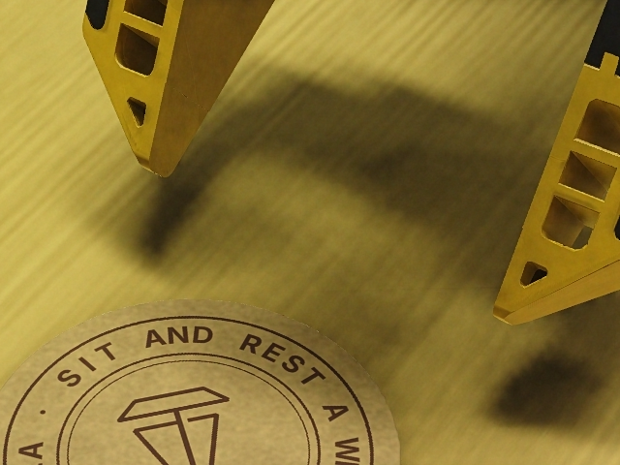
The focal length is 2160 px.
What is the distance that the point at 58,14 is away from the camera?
614mm

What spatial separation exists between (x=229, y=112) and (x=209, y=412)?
112 mm

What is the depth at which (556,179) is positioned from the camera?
1.552 feet

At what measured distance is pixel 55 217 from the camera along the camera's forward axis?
554mm

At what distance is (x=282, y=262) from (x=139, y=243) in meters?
0.04

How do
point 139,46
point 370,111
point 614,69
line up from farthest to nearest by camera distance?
point 370,111 > point 139,46 > point 614,69

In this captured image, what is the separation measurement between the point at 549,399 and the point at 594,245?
0.175ft

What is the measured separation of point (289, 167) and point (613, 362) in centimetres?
10.4

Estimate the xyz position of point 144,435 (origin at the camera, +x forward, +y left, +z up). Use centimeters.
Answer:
(49.4, 3.8, -4.6)

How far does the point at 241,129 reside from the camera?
0.58m

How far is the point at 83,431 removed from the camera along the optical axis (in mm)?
495

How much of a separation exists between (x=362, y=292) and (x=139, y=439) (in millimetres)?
74

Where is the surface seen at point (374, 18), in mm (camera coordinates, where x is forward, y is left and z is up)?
(614, -18, 61)

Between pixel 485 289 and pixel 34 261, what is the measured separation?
0.11m

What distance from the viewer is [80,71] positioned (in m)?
0.60

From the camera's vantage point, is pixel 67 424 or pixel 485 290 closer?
pixel 67 424

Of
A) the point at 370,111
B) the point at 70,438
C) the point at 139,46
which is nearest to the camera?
the point at 70,438

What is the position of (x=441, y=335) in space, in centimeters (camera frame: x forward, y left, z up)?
(52.5, -3.2, -2.5)

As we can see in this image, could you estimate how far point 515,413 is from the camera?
0.51 m

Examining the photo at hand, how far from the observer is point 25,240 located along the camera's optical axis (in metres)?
0.55

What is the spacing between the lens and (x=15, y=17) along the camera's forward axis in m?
0.61

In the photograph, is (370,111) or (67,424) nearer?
(67,424)
